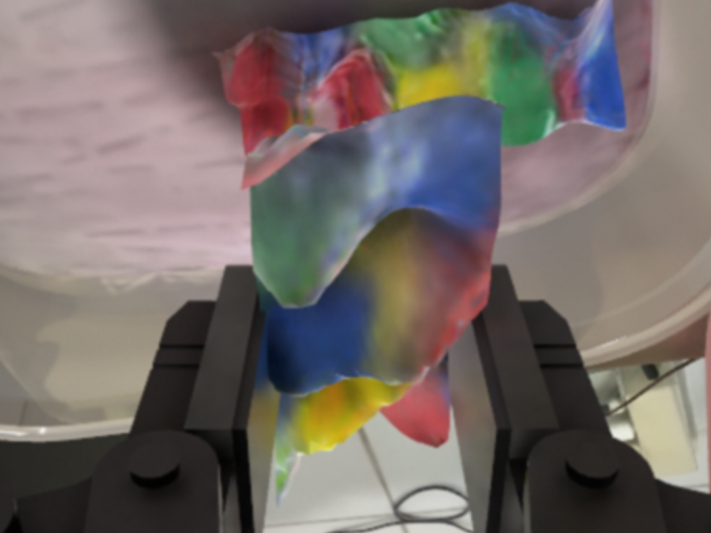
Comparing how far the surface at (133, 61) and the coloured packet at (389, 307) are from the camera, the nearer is the coloured packet at (389, 307).
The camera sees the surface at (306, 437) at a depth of 13.9 cm.
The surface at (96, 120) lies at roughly 18.5 cm from the camera.
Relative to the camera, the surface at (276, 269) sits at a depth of 9.8 cm.
